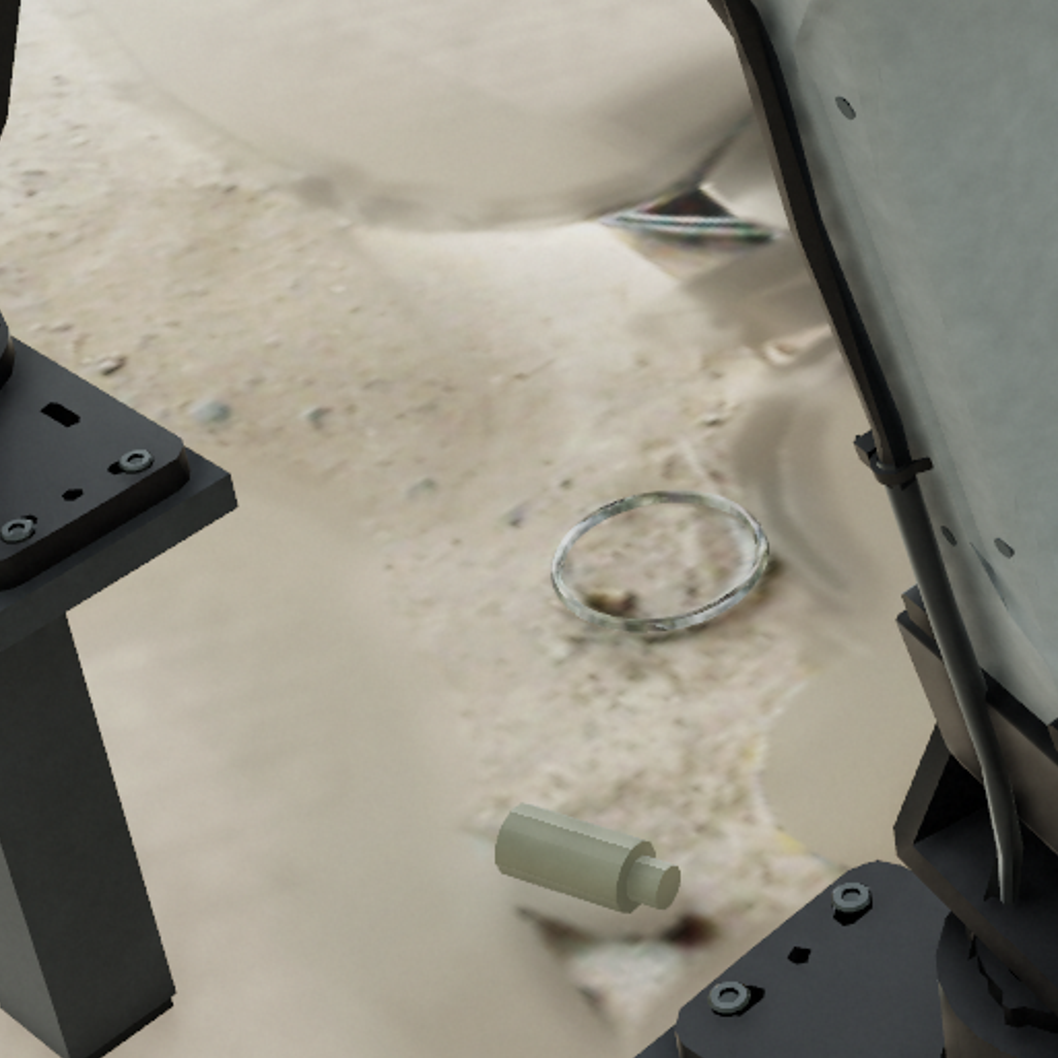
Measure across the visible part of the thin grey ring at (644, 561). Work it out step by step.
Real span ≈ 8.5 cm
Edges: (553, 561), (767, 561)
Apparent span = 767 - 553 = 214 px
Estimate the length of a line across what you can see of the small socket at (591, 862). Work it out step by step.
Real span ≈ 6.6 cm
Edges: (499, 833), (678, 890)
Apparent span = sqrt((678 - 499)^2 + (890 - 833)^2) = 188 px
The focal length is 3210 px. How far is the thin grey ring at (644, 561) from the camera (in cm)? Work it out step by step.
Distance = focal length * real span / apparent span = 3210 * 8.5 / 214 = 127.5 cm
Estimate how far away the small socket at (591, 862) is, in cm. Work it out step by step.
Distance = focal length * real span / apparent span = 3210 * 6.6 / 188 = 112.7 cm
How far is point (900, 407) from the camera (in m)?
0.538
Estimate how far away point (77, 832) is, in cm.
101.8
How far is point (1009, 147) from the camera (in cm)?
49.3
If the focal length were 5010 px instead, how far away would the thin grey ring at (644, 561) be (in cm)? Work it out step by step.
Distance = focal length * real span / apparent span = 5010 * 8.5 / 214 = 199.0 cm
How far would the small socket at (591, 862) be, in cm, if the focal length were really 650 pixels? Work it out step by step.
Distance = focal length * real span / apparent span = 650 * 6.6 / 188 = 22.8 cm
